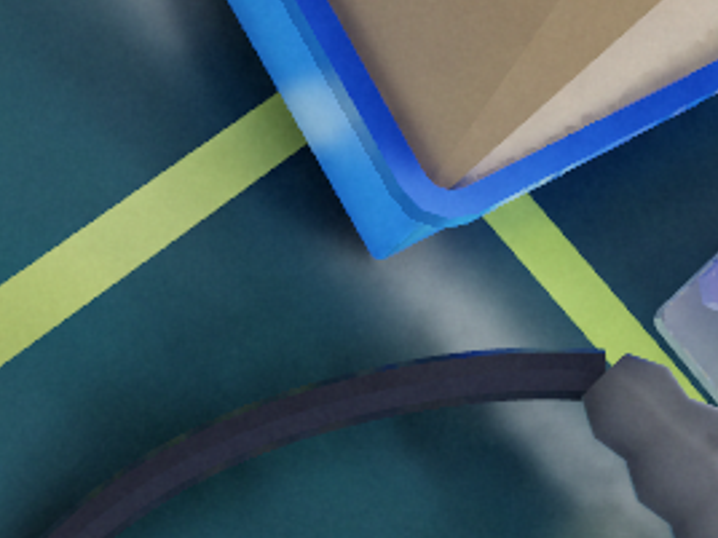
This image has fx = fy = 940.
Q1. What's the depth to point column 65, row 44?
(a) 0.186 m
(b) 0.393 m
A1. a

Q2. What's the depth to point column 403, row 70?
(a) 0.123 m
(b) 0.077 m
A2. a

Q3. What's the depth to point column 421, row 78?
(a) 0.118 m
(b) 0.036 m
(c) 0.065 m
A3. a

